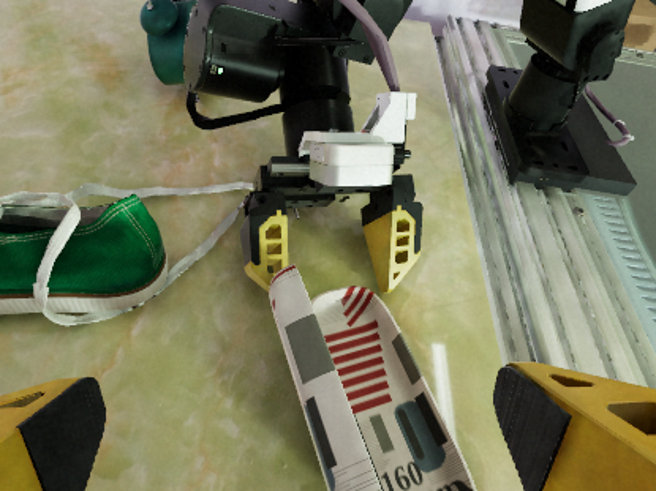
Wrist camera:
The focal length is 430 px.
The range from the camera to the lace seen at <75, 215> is twenty-five centimetres.
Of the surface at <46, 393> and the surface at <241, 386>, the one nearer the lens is the surface at <46, 393>.
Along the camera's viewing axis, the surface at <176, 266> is thirty-two centimetres out.
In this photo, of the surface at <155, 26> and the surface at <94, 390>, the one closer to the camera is the surface at <94, 390>.
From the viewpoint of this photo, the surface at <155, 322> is thirty centimetres away.
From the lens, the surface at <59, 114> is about forty-one centimetres away.
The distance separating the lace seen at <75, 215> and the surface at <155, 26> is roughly twenty-three centimetres.
